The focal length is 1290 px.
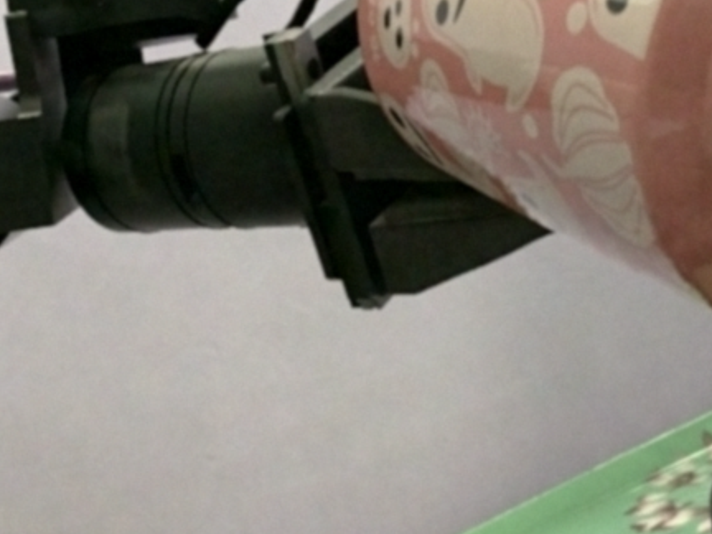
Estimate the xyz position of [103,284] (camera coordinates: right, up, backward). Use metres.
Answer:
(-0.156, -0.011, -0.783)

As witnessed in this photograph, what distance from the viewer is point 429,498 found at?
837 millimetres

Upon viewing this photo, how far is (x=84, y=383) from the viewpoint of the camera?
782mm

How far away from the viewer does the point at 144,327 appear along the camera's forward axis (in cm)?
79.0

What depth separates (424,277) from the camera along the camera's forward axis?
33.8 cm

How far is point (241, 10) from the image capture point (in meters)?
0.802

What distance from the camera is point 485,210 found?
0.319 m

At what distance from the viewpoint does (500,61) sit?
0.730 feet

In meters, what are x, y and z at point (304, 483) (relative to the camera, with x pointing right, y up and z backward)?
(-0.033, -0.138, -0.817)

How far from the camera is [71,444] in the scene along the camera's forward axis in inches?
30.72

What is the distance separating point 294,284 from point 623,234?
613mm

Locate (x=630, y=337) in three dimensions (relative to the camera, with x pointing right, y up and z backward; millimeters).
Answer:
(180, -47, -868)

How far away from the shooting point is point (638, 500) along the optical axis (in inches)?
30.76
